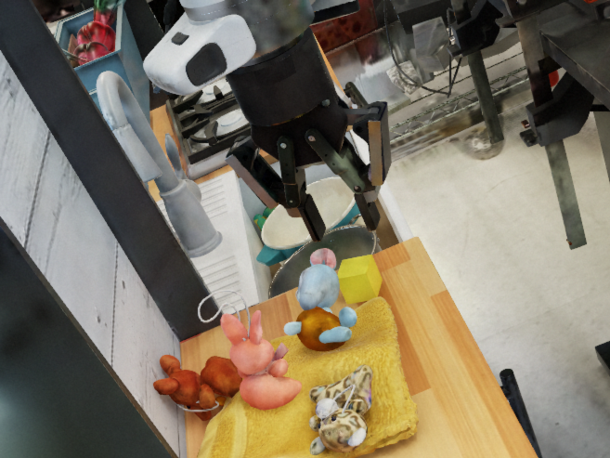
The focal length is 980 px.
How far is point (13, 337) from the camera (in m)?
0.521
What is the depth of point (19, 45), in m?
0.762
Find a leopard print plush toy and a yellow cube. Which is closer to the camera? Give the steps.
Leopard print plush toy: at (344, 431), depth ≈ 68.7 cm
Yellow cube: at (362, 278), depth ≈ 85.8 cm
Comparison: 68.7 < 85.8
Answer: leopard print plush toy
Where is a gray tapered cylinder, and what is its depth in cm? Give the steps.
Position in the image: (201, 228)
Edges: (171, 189), (209, 252)
Apparent size = √((209 − 171)² + (252 − 189)²) = 74 px
True size ≈ 7.8 cm
Distance = focal length × true size ÷ apparent size = 980 × 7.8 ÷ 74 = 103.3 cm
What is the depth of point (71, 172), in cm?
81.3
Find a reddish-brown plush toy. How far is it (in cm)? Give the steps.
Position in the image: (192, 385)
Edges: (169, 376), (235, 394)
Apparent size = √((235 − 169)² + (394 − 376)²) = 68 px
True size ≈ 5.6 cm
Distance = focal length × true size ÷ apparent size = 980 × 5.6 ÷ 68 = 80.7 cm
